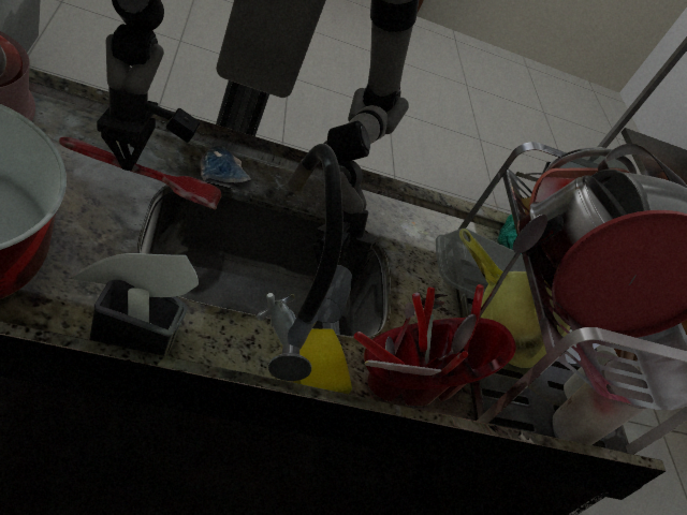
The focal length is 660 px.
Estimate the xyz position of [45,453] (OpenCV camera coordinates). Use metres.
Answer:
(-0.675, 0.444, 1.497)

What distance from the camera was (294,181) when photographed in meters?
1.00

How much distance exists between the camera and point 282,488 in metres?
1.65

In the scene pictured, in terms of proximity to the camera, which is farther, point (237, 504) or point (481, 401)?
point (237, 504)

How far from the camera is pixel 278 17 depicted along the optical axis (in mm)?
1310

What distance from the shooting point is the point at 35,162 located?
98.3cm

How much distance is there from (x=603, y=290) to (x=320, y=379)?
0.44 m

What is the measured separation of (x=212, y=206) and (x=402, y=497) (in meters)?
1.04

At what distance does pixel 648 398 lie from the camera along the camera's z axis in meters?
1.00

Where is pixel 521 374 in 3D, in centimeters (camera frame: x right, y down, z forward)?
(31.3, 20.7, 116.5)

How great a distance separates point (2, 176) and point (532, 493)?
42.93 inches

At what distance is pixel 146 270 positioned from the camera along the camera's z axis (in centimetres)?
80.9

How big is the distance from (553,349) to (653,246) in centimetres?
21.0

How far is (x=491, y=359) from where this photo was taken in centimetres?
102.6

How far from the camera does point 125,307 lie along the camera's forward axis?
0.87 m

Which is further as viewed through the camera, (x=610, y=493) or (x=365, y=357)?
(x=610, y=493)

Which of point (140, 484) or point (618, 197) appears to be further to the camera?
point (140, 484)
